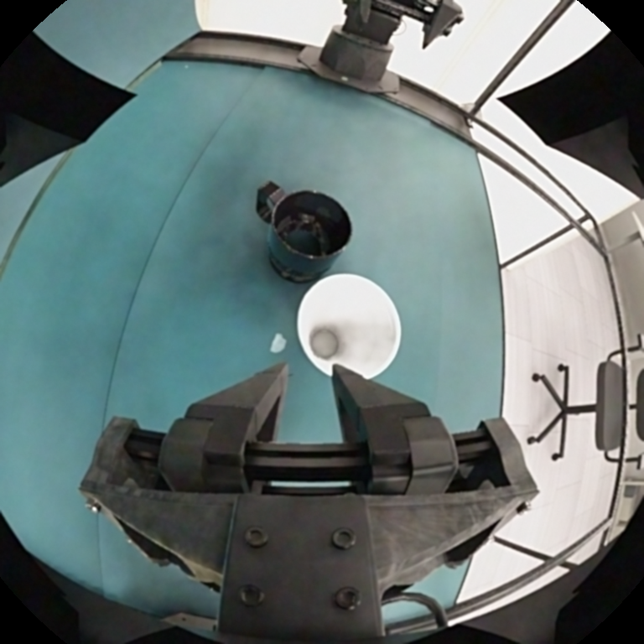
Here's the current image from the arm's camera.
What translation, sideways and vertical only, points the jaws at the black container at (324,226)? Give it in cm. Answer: Jog 1 cm right and 5 cm up.
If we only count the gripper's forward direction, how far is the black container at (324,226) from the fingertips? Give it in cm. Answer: 16 cm forward.
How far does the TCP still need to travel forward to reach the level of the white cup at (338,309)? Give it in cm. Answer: About 10 cm along the axis.
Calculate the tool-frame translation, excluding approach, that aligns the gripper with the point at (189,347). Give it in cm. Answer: You'd move 12 cm left and 4 cm down.
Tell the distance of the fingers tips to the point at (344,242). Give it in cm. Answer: The point at (344,242) is 14 cm away.
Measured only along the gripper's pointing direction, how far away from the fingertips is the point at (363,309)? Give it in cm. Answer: Approx. 9 cm.
